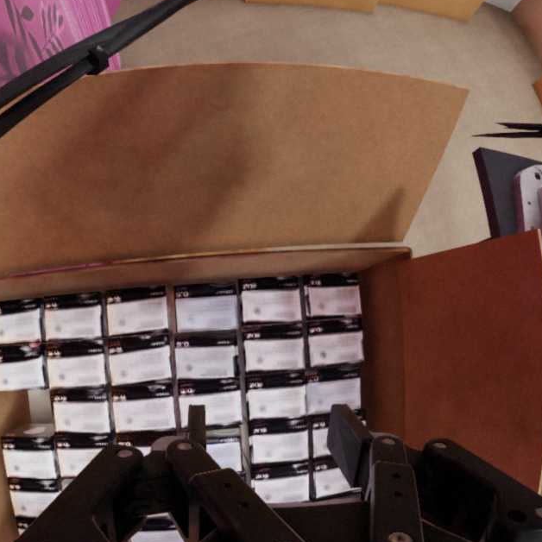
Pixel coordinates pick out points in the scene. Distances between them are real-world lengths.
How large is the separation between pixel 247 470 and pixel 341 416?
0.201 meters

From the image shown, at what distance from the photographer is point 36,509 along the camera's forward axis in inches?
9.54

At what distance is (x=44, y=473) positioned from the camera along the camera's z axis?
0.251 meters

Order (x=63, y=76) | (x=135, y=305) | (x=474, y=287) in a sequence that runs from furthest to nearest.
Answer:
(x=135, y=305)
(x=474, y=287)
(x=63, y=76)

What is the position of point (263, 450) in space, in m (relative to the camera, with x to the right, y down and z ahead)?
(-0.003, 0.145, 0.291)

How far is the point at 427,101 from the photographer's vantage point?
0.180 metres

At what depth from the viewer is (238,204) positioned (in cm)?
21.6

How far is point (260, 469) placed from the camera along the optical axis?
28.8cm

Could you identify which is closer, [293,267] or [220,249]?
[220,249]

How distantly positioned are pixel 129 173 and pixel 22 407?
0.286 m

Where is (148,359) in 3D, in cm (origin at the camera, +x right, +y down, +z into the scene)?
(-9.5, 6.8, 28.6)

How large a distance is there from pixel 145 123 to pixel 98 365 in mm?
198

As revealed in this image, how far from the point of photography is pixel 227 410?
29.1 centimetres

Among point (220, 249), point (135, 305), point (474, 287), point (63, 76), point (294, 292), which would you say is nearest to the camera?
point (63, 76)

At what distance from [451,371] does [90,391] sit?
26.3 centimetres

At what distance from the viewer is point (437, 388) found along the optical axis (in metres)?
0.226

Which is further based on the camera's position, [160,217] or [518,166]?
[518,166]

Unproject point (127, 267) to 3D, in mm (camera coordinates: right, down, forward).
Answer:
(-87, -3, 225)

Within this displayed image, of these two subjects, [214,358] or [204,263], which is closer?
[204,263]

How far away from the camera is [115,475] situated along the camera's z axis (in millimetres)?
87

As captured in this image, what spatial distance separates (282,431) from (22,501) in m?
0.238

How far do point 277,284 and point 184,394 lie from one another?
11.6 centimetres

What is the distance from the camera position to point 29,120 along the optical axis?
144mm
